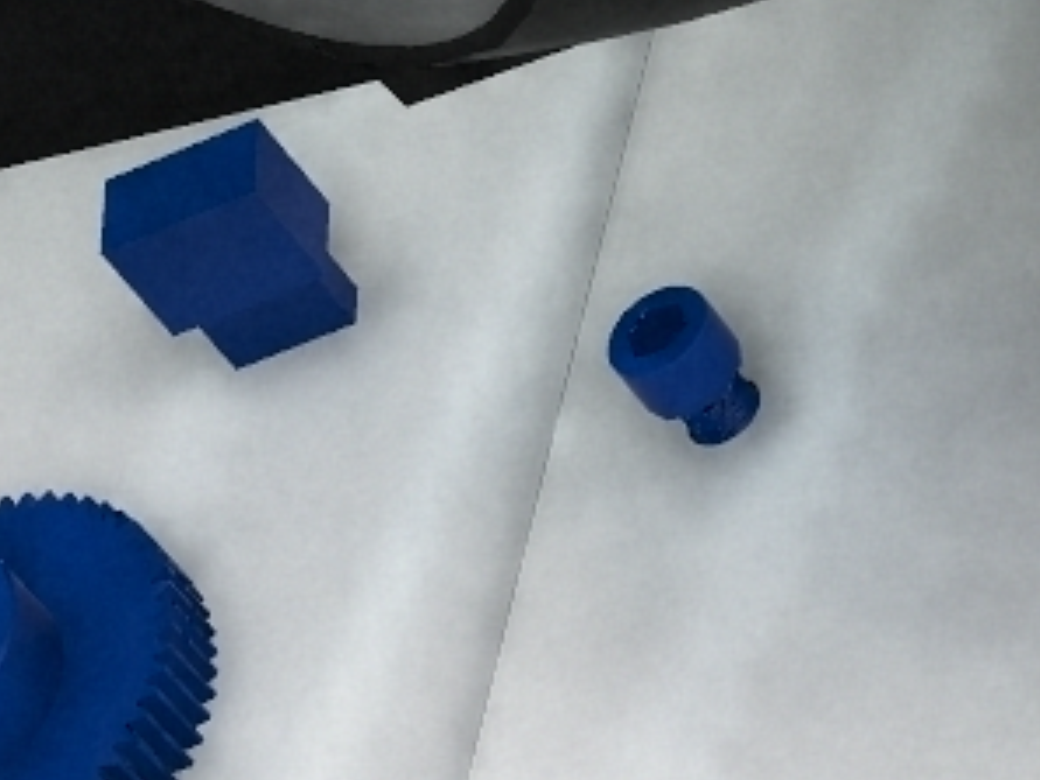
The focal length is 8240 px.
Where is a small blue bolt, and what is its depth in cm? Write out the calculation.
Location: (674, 341)
Endpoints: (634, 301), (739, 433)
Apparent span = sqrt((739 - 634)^2 + (433 - 301)^2) = 169 px
True span: about 1.8 cm
Depth = focal length * true span / apparent span = 8240 * 1.8 / 169 = 87.8 cm
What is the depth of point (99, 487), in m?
0.972
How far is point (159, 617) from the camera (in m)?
0.937
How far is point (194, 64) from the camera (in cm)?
102.2
